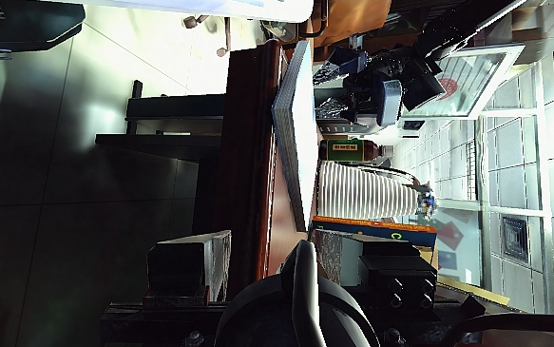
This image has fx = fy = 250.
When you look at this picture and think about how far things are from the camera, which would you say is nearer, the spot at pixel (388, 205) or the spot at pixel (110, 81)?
the spot at pixel (388, 205)
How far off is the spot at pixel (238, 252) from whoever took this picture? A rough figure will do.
That's 26 centimeters.
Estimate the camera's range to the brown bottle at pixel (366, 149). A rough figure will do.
About 63 centimeters.
